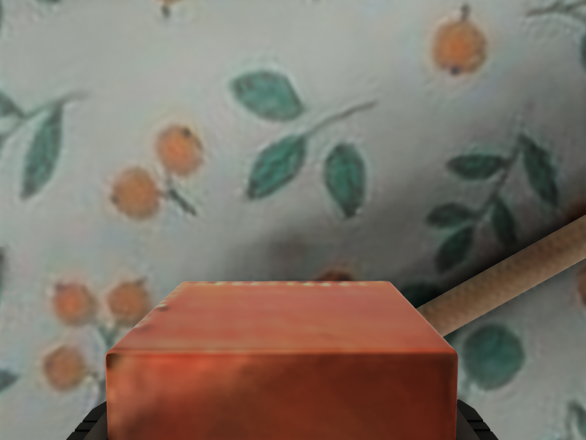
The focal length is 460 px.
Please say if the wooden stick is on the left or right of the tool. right
Looking down the gripper's axis, how far ahead of the tips is the wooden stick (inches)? 3.0
Which vertical adjustment, up or down in the camera picture, aims the jaws straight at the wooden stick? up
